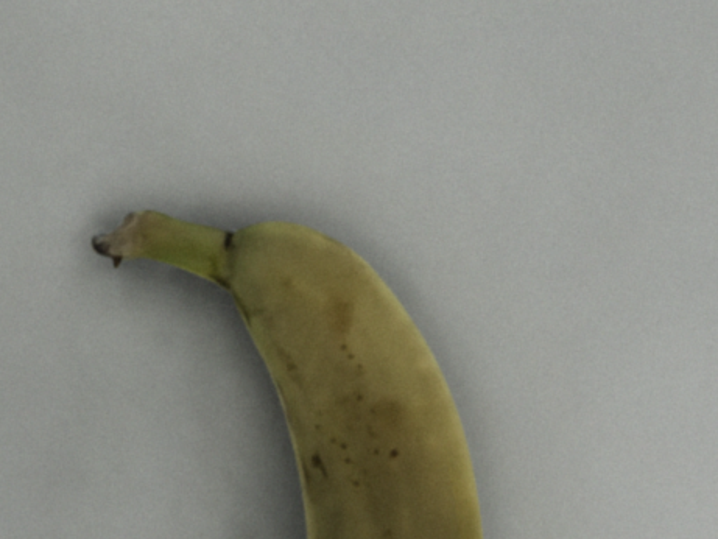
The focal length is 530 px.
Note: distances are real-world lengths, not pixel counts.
**Question:** distance between pixel (109, 460) and pixel (675, 346)? Spell it out.
**Answer:** Sixteen centimetres

**Question:** Tell me how far into the scene pixel (605, 150) sits, measured from the camera. Spell it out.
**Answer:** Sixteen centimetres

**Question:** In the actual world, pixel (443, 491) is how far from pixel (605, 150)? Spell it out.
**Answer:** Eleven centimetres

